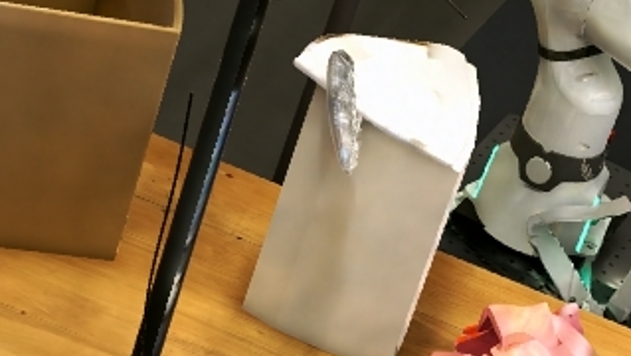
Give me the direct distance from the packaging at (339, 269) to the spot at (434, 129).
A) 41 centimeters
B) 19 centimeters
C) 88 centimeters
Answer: B
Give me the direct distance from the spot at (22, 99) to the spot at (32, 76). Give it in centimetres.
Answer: 3 centimeters.
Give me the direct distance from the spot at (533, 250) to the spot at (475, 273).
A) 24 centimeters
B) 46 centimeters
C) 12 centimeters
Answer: A
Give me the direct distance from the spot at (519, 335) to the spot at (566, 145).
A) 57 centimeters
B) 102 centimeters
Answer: A
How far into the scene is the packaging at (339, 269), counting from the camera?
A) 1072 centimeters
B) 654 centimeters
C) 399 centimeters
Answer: C
